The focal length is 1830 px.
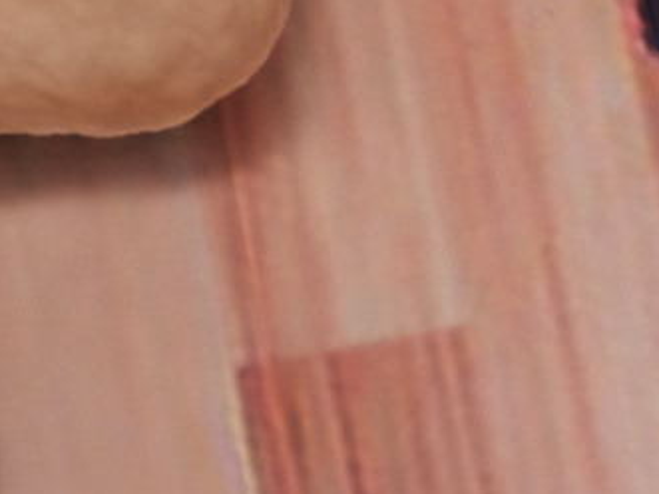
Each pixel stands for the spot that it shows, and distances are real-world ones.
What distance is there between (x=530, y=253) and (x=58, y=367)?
6.1 centimetres

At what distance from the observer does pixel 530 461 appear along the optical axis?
22.8 centimetres

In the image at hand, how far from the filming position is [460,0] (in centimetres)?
23.5

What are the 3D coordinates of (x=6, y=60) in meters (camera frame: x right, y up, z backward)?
(-0.033, 0.019, -0.190)

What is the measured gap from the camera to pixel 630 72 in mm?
238

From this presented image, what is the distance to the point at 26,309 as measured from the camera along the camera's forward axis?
8.54 inches

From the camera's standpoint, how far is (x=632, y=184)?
236 millimetres

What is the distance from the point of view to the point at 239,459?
0.220m

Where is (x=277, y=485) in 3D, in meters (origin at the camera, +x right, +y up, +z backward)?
(-0.006, -0.029, -0.220)

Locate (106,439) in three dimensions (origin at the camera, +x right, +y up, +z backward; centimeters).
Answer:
(-2.6, -2.3, -21.7)

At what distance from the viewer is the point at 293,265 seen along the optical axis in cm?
22.5

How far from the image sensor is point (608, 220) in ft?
0.770

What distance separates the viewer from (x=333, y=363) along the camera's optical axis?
0.735 feet

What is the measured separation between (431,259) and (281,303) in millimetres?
20
